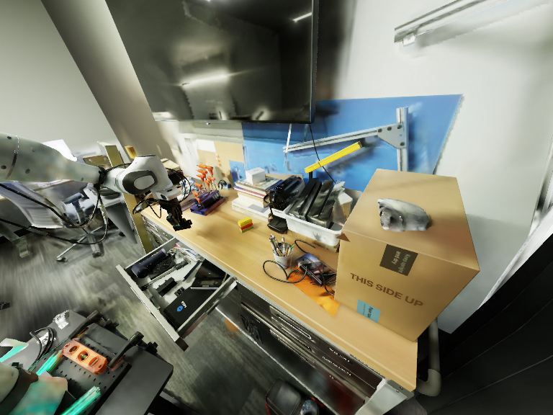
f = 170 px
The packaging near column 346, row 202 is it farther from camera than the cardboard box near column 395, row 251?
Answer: yes
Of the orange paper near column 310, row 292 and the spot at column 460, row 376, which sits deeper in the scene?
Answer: spot at column 460, row 376
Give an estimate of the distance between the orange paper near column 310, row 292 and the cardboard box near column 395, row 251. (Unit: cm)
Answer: 34.1
